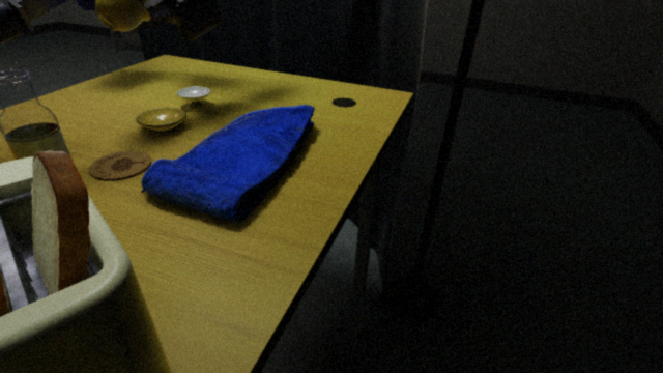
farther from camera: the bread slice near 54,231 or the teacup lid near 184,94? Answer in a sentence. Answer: The more distant is the teacup lid.
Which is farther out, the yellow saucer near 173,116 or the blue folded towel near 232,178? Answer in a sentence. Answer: The yellow saucer lies farther out.
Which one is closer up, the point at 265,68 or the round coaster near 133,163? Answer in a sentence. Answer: The closer one is the round coaster near 133,163.
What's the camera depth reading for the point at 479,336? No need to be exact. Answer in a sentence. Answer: The camera is 126 centimeters from the point at 479,336.
